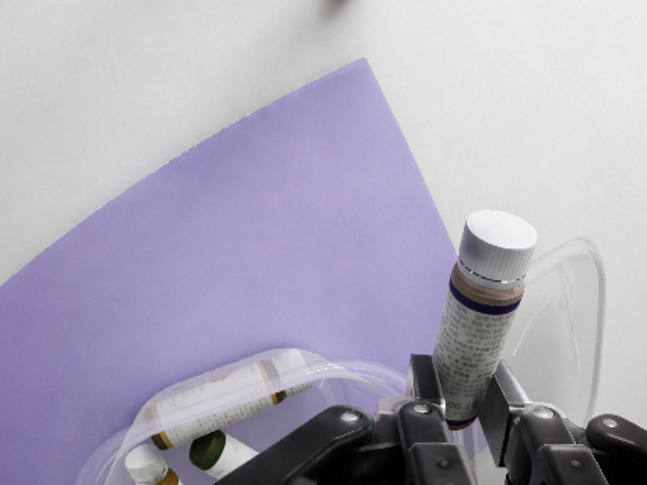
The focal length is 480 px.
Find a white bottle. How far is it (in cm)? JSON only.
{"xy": [458, 340], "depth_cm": 14.1}
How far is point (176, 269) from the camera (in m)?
0.20
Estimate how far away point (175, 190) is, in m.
0.19
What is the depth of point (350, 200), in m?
0.23
